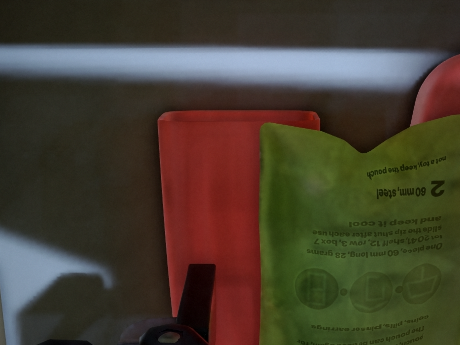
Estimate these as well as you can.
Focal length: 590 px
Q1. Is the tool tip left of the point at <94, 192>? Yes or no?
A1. No.

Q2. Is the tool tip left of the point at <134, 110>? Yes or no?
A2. No.

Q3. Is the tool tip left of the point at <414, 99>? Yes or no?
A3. Yes.

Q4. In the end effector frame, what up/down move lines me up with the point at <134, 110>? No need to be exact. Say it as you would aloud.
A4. Up: five centimetres.

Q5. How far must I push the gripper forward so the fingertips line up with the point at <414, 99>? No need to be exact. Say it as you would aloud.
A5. Two centimetres.

